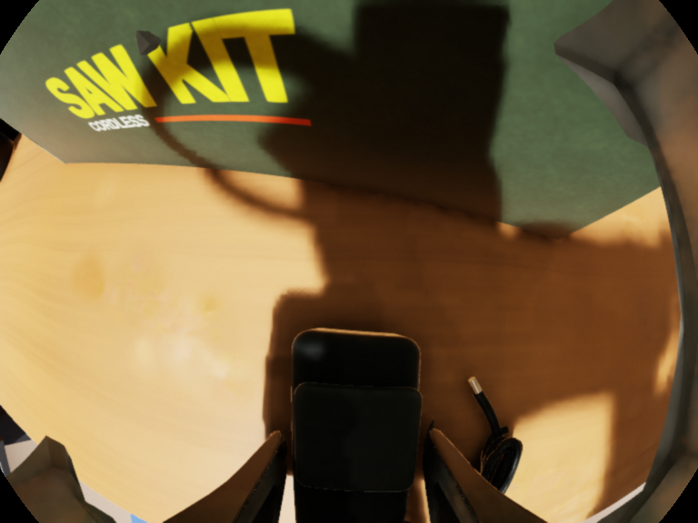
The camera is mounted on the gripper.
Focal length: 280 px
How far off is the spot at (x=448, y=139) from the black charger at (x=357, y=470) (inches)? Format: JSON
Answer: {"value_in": 3.9}
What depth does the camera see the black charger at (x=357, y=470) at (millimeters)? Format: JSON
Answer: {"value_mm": 64}
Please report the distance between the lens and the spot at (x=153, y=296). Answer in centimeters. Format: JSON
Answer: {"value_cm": 11.2}
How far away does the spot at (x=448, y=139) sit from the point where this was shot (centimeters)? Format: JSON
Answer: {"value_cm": 7.4}
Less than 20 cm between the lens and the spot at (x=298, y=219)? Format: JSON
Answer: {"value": true}
